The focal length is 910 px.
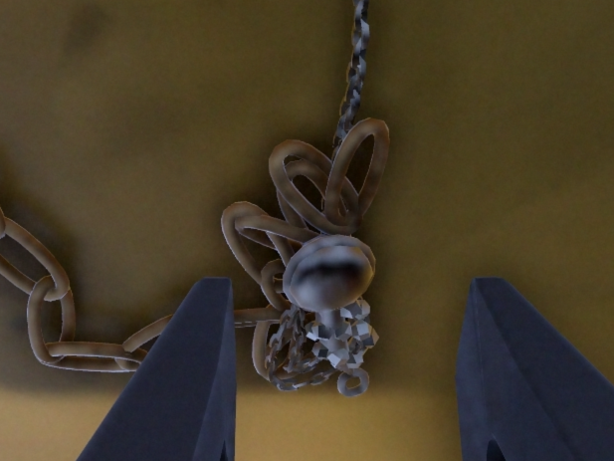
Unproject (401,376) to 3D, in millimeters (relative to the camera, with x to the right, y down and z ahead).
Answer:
(12, 18, 114)

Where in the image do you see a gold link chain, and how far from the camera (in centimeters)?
(320, 175), 8.9 centimeters

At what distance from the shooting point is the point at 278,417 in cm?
11.9

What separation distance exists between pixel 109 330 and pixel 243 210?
1.07 inches

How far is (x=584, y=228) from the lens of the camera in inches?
3.87

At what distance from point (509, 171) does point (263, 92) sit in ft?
0.087

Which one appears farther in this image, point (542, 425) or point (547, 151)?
point (547, 151)

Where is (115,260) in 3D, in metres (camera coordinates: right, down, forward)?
(-0.021, 0.003, 0.100)

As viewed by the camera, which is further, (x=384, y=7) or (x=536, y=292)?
(x=536, y=292)

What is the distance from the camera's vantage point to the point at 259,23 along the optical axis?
0.082 meters

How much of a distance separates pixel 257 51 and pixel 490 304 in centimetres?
3.1

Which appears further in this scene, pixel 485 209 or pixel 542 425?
pixel 485 209

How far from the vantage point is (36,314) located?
3.87 inches

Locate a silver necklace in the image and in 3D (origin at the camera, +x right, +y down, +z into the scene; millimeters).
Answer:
[334,281], at (3, 5, 91)

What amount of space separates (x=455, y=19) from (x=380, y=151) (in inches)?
0.56

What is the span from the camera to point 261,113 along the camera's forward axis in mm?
88

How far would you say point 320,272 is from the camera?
9.0cm

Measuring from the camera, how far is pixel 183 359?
6.9 centimetres

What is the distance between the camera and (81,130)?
0.291ft
